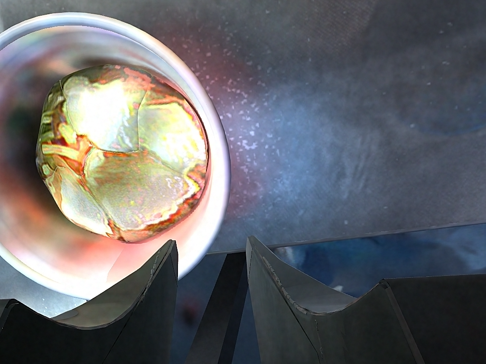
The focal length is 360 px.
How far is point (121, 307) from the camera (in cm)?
7.8
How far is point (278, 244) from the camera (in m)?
0.294
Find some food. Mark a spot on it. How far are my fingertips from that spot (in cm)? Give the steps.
Where the fingertips would meet: at (210, 234), depth: about 14.5 cm
Food: at (95, 113), depth: about 22.3 cm
Forward = object depth - fingertip depth = 22.3 - 14.5 = 7.8 cm
Right of the fingertips: about -7.9 cm
Down from the fingertips: about -6.4 cm
Straight-line distance = sqrt(forward^2 + right^2 + down^2) = sqrt(7.8^2 + (-7.9)^2 + (-6.4)^2) = 12.8 cm
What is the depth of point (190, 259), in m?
0.210
